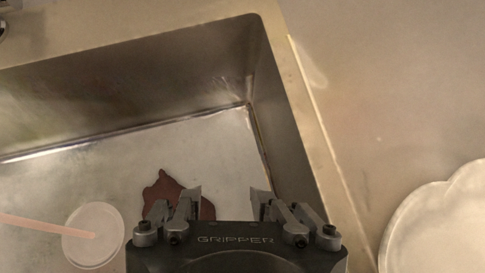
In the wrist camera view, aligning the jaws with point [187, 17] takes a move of forty millimetres left and one hundred sixty-eight millimetres up.
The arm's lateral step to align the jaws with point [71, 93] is two hundred nine millimetres left.
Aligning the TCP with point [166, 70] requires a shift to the left.
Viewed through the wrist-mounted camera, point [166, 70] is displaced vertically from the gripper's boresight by one hundred thirteen millimetres up.
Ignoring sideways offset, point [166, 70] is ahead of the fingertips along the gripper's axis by one hundred seventy-four millimetres.
